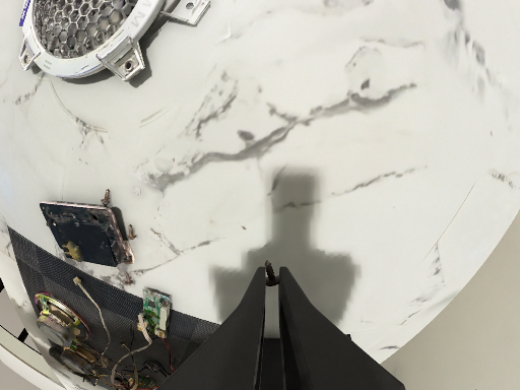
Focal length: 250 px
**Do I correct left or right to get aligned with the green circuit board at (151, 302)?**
Left, no doubt.

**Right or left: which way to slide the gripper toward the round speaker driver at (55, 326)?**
Going by the photo, left.

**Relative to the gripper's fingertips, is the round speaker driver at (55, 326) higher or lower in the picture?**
In the picture, the round speaker driver at (55, 326) appears lower than the gripper's fingertips.

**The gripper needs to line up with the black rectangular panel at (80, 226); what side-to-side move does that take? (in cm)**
Something like 13.6 centimeters left.

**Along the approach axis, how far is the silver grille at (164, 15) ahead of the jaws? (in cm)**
It's 4.9 centimeters.

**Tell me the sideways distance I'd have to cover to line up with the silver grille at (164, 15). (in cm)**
About 5.5 centimeters left.

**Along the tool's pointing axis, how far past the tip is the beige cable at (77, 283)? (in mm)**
37 millimeters more.

